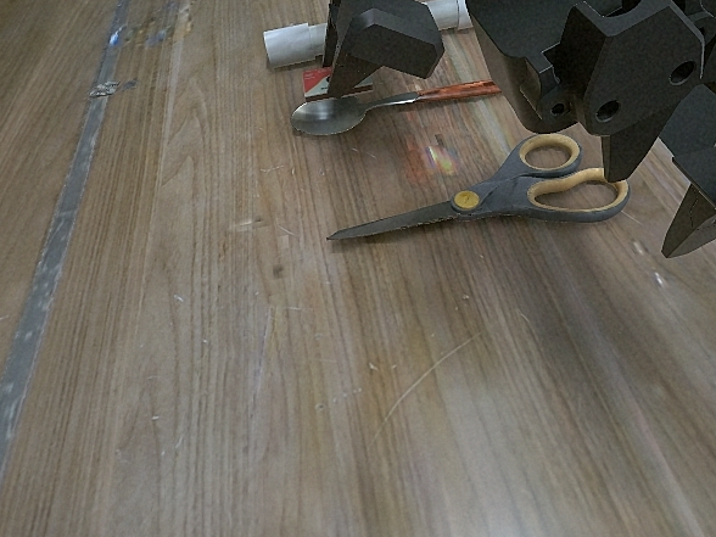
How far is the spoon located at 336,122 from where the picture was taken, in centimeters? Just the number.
43.2
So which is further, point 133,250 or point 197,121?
point 197,121
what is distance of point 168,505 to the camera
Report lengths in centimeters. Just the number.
25.7
